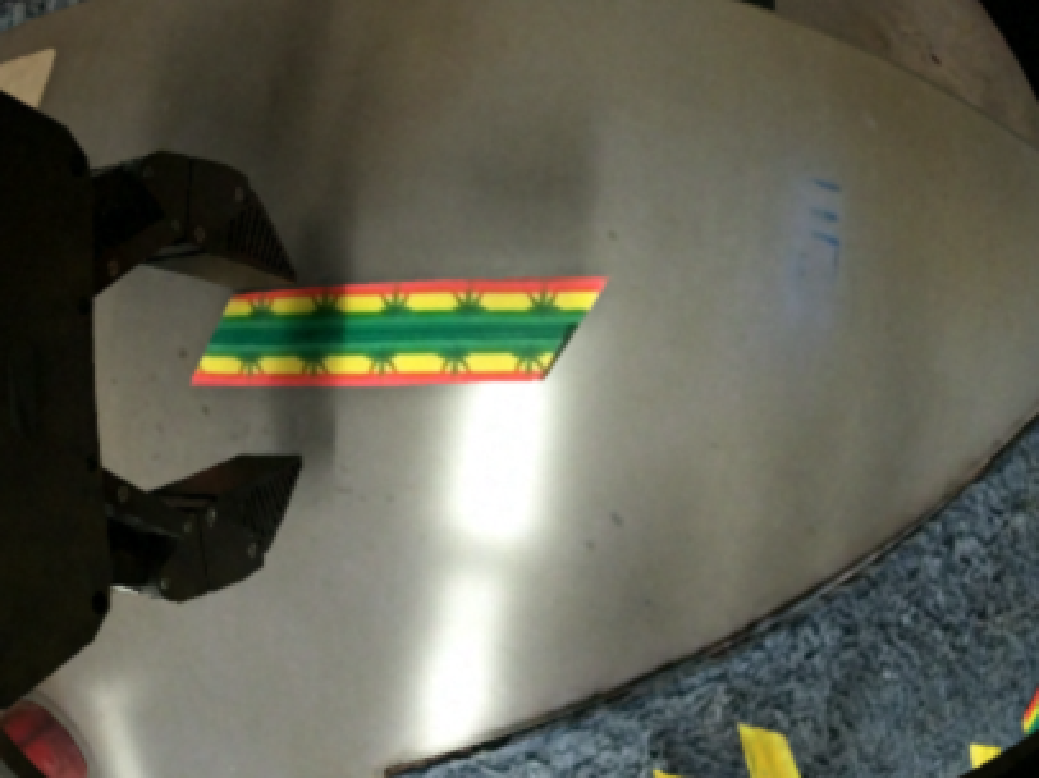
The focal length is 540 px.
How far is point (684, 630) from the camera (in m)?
0.243
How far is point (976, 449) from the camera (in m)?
0.224
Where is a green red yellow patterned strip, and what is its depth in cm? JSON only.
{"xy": [413, 341], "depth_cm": 23.9}
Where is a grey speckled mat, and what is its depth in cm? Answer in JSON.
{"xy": [1017, 571], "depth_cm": 18.9}
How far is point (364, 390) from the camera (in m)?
0.245
